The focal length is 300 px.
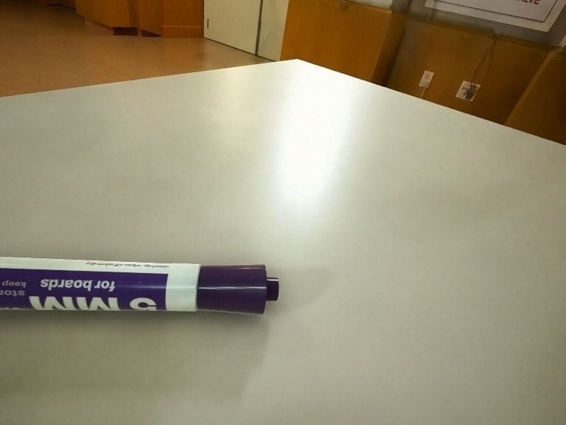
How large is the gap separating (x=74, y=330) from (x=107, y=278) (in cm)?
2.2

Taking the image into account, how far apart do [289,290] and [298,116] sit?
214mm

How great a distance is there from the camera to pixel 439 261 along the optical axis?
160 millimetres

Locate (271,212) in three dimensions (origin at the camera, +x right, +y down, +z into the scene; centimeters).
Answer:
(-0.6, 0.0, 17.0)

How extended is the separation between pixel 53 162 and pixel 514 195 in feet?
1.06

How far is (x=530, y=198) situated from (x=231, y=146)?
0.24 meters

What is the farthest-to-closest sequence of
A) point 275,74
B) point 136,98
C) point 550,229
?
point 275,74 > point 136,98 > point 550,229

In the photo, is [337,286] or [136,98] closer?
[337,286]

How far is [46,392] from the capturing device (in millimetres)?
87

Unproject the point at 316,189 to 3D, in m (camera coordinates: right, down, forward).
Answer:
(0.022, -0.015, 0.197)

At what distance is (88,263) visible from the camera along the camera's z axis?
0.337 ft

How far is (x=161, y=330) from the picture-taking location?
106 millimetres

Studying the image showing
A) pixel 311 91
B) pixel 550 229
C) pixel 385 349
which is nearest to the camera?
pixel 385 349

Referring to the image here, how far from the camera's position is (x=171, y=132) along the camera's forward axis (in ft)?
0.74

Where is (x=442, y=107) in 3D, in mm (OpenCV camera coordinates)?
(223, -147, 423)

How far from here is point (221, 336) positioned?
10.8cm

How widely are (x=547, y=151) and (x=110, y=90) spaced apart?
1.514 ft

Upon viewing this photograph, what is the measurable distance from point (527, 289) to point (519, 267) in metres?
0.02

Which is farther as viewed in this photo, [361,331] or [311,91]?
[311,91]

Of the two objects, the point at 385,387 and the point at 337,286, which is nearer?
the point at 385,387

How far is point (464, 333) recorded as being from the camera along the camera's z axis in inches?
4.99

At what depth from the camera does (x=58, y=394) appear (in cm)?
8.7

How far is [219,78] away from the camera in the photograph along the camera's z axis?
357mm
